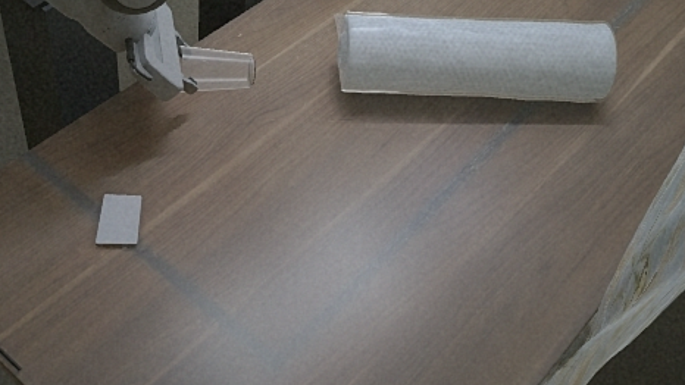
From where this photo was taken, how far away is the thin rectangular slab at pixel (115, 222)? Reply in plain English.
Maybe 1.22m.
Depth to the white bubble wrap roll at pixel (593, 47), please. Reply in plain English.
Its depth is about 1.40m.
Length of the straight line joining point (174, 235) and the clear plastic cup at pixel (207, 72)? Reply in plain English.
It comes to 0.26m.
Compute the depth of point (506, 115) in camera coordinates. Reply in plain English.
Its depth is about 1.45m.
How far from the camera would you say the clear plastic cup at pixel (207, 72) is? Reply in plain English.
It's 1.34m away.
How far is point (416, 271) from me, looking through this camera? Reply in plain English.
I'd say 1.24m.
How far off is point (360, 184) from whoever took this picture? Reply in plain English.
Looks like 1.32m.
